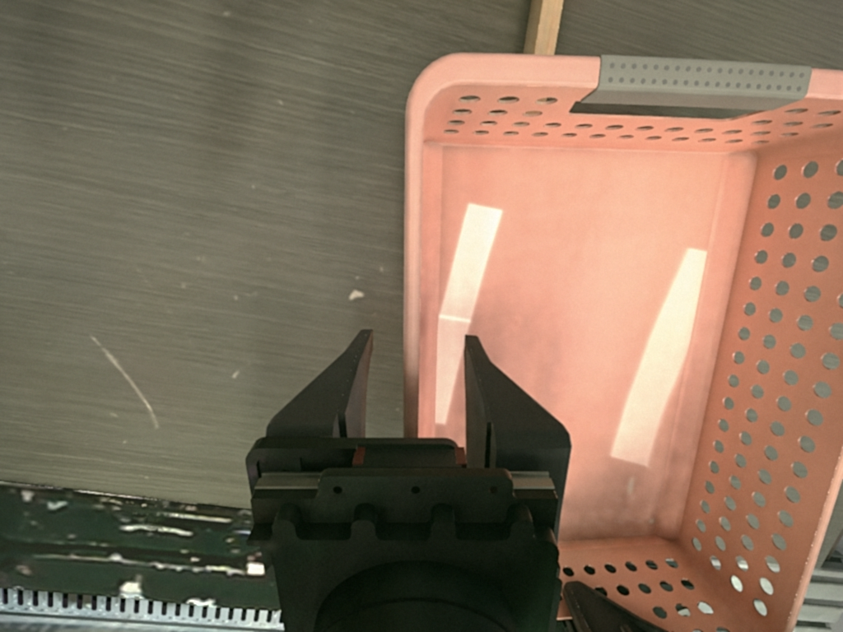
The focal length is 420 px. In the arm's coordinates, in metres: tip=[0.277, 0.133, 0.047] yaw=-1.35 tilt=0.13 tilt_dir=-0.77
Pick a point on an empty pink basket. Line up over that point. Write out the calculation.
Empty pink basket: at (587, 313)
Where the gripper would land: (417, 356)
Gap right in the picture ≈ 0.109 m
Gap up in the picture ≈ 0.007 m
Picture right, in the arm's axes = (cos(yaw), sin(yaw)) = (cos(-1.35), sin(-1.35)) = (0.219, -0.976)
Picture up, in the arm's axes = (-sin(yaw), cos(yaw)) = (0.976, 0.219)
Move = gap right · picture right + gap up · picture up = 0.109 · (0.219, -0.976) + 0.007 · (0.976, 0.219) = (0.031, -0.105) m
Target = tip + move = (0.277, 0.133) + (0.031, -0.105) = (0.308, 0.028) m
Distance to move = √(0.031² + (-0.105)²) = 0.109 m
Already lined up (within 0.02 m)? 0.109 ≥ 0.02, so no
